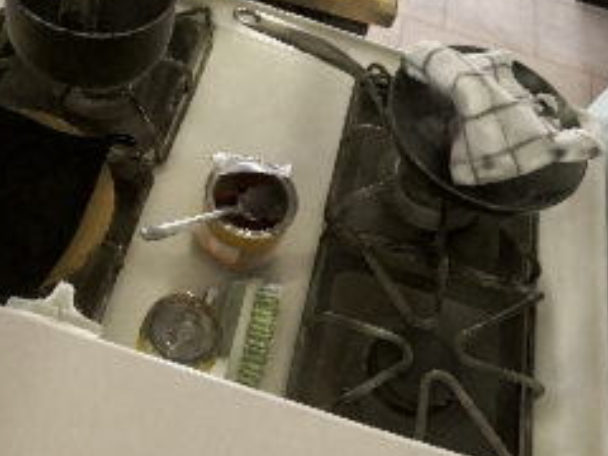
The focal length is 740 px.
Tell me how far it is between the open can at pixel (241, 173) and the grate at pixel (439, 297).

around 212 millimeters

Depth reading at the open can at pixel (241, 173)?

around 690 millimeters

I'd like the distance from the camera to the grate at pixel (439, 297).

around 687 millimeters

